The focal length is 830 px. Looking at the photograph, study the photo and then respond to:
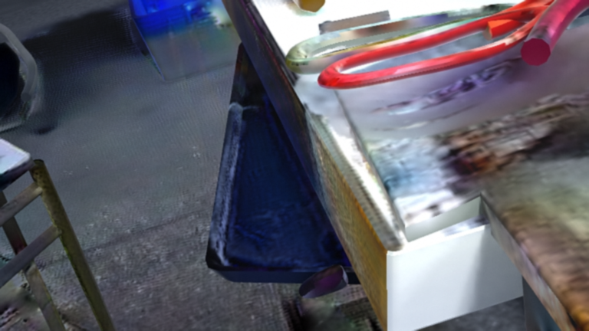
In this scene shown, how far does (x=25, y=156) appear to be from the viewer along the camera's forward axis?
1205 mm

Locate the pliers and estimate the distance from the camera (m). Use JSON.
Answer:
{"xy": [545, 37], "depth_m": 0.296}

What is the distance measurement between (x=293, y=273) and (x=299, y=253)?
0.020 meters

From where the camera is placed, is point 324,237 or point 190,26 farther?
point 190,26

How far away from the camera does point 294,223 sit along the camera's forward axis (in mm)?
394

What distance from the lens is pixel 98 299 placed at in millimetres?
1387

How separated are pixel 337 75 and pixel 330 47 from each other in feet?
0.244

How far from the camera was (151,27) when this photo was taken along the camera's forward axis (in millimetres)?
2383

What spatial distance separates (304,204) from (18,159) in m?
0.891

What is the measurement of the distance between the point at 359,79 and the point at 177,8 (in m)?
2.131

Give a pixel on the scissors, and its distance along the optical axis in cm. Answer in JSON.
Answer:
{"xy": [494, 23], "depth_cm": 34.2}

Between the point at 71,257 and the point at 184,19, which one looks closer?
the point at 71,257

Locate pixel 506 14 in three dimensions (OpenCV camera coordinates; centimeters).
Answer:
(8.7, -6.2, 34.2)

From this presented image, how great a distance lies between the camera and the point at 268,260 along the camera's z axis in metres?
0.373

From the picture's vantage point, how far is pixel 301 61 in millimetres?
352

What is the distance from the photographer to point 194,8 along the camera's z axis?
2381 millimetres

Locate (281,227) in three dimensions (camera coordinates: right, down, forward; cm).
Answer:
(-0.6, 3.0, 39.4)

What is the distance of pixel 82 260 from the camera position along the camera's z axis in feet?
4.371

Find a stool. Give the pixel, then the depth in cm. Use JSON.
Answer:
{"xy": [14, 155], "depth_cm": 121.4}

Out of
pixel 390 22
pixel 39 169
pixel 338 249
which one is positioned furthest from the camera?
pixel 39 169
